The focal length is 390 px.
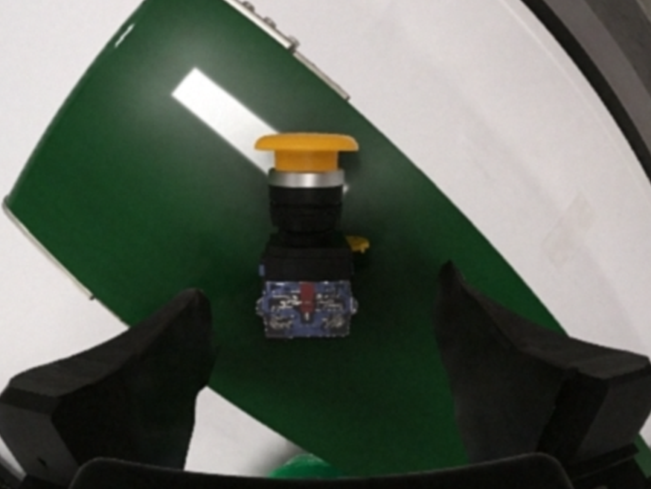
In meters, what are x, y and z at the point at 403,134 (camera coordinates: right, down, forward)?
(0.048, -0.067, 0.228)

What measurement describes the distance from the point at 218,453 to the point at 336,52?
295mm

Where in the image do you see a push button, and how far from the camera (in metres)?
(314, 264), 0.136 metres

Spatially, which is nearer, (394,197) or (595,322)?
(394,197)

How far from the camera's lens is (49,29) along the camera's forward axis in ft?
0.623

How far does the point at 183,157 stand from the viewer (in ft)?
0.505

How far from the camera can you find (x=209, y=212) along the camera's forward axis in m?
0.160

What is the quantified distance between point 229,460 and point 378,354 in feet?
0.573

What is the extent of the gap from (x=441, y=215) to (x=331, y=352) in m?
0.081

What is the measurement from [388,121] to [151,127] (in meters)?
0.138

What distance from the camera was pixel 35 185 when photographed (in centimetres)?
14.8

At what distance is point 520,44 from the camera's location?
22.2cm

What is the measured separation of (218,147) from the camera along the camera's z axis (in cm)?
15.4

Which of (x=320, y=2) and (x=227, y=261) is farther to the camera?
(x=320, y=2)

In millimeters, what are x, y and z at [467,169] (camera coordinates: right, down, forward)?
(92, -48, 236)

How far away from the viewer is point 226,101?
0.151 metres

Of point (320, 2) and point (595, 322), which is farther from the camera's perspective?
point (595, 322)

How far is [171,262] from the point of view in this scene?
16.2cm
